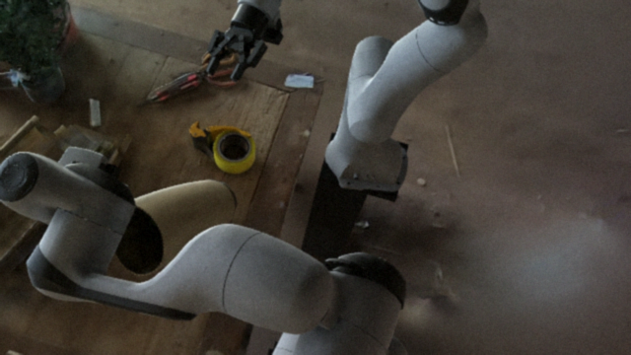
(1) Guess how far the small grey rectangular block at (94, 106) is from the lens. Measure in metres.
Solution: 1.64
(2) Guess how far the yellow tape dispenser at (226, 138) is from the lens. Measure in metres.
Solution: 1.60
(3) Guess how far the scissors at (223, 84) is from the lens. Measure in metres.
Solution: 1.71
(4) Guess how far the spot at pixel (342, 156) is from the lens. Measure in metres.
Solution: 1.55
